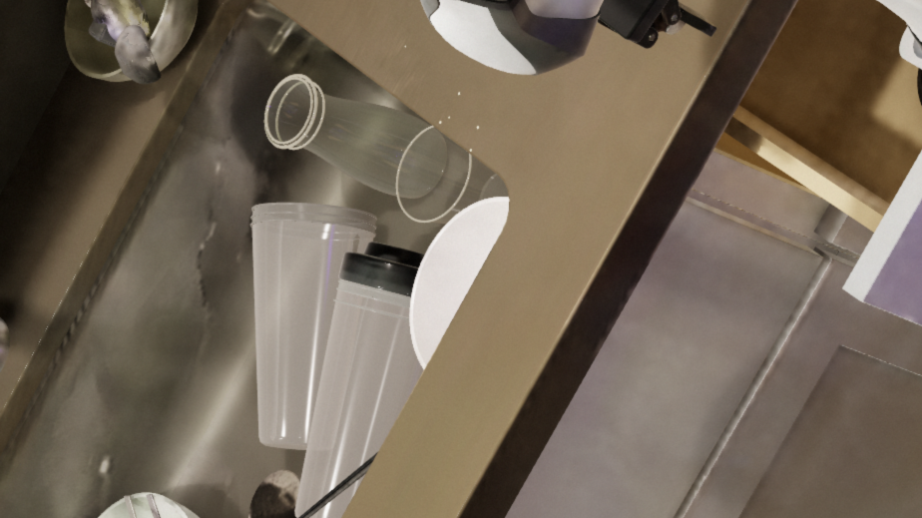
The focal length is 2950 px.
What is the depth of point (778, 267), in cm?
207.4
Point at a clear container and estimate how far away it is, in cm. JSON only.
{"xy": [358, 148], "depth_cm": 229.5}
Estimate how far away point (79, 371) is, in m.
2.370
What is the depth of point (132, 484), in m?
2.454
